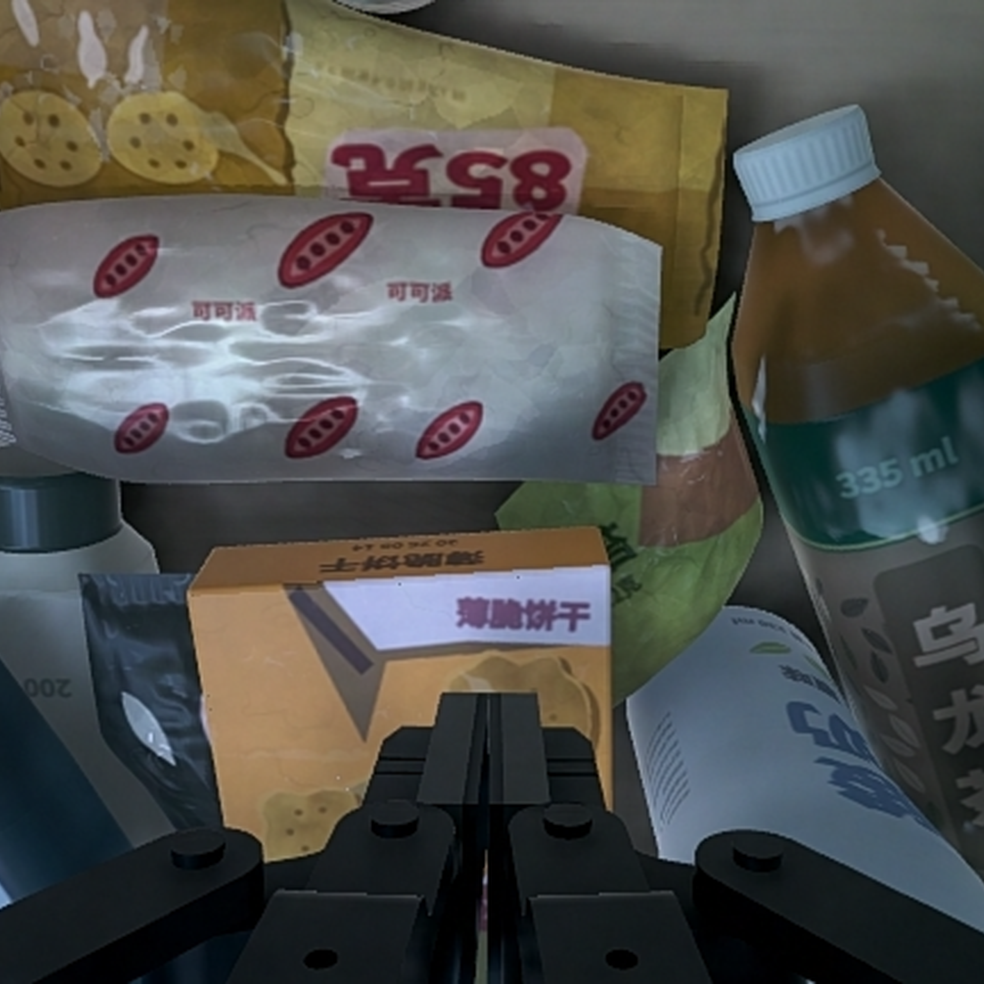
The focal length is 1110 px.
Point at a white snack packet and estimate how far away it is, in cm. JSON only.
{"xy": [258, 324], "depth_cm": 23.5}
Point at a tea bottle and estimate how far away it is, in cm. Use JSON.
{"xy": [914, 472], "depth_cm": 24.0}
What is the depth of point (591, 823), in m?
0.111
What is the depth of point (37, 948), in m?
0.090
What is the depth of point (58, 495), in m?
0.262
